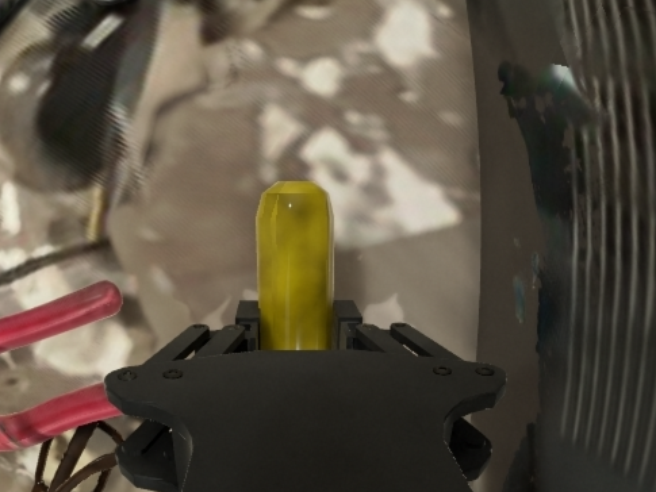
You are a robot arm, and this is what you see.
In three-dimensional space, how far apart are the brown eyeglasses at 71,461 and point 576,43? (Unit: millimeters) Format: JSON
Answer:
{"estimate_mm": 241}
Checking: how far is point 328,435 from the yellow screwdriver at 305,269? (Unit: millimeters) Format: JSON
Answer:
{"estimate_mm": 76}
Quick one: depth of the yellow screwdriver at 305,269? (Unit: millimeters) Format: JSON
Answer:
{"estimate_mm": 147}
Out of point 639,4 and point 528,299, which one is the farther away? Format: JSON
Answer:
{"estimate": "point 528,299"}
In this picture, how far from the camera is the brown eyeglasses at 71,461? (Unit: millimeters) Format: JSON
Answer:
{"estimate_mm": 157}
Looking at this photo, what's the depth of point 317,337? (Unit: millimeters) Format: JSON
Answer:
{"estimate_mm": 151}
